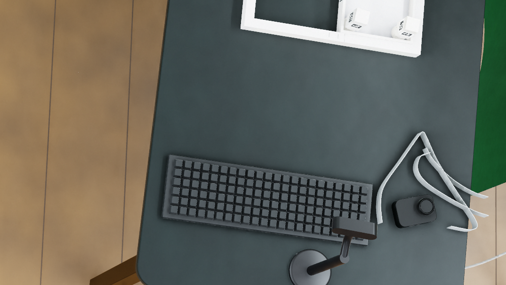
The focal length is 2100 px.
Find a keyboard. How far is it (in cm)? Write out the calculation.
Location: (278, 193)
Endpoints: (164, 186), (370, 214)
Size in pixels = sqrt((370 - 164)**2 + (214 - 186)**2) = 208 px
Physical size ~ 43.9 cm
Distance from the camera = focal length * physical size / size in pixels = 2100 * 43.9 / 208 = 443.2 cm
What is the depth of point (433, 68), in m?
4.496
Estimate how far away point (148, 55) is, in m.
5.082
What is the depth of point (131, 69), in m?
5.061
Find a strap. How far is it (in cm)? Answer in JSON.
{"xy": [428, 151], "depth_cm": 442.0}
